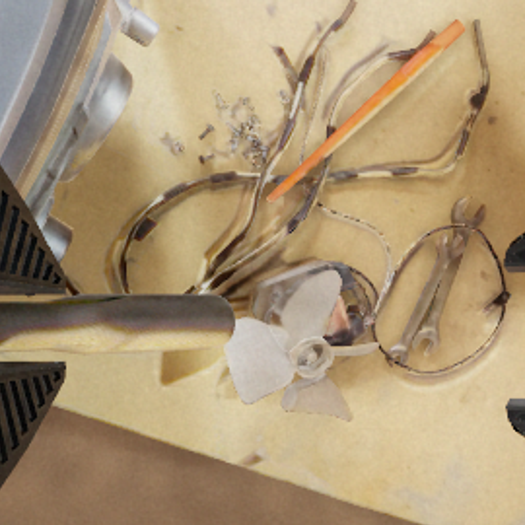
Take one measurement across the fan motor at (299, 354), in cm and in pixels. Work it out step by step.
Real span ≈ 10.7 cm
Opposite edges: (289, 412), (316, 260)
Apparent span = √((316 − 289)² + (412 − 260)²) = 154 px
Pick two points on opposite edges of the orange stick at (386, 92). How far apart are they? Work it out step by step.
Real span ≈ 17.5 cm
Opposite edges: (269, 201), (461, 23)
Apparent span = √((461 − 269)² + (201 − 23)²) = 262 px
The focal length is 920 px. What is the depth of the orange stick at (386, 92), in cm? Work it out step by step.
Distance = focal length × real span / apparent span = 920 × 17.5 / 262 = 61.5 cm
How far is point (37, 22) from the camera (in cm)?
23.2
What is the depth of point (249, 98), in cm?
58.8
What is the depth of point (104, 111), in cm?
37.7
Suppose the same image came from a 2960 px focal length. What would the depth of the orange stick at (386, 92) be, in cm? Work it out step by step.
Distance = focal length × real span / apparent span = 2960 × 17.5 / 262 = 197.7 cm
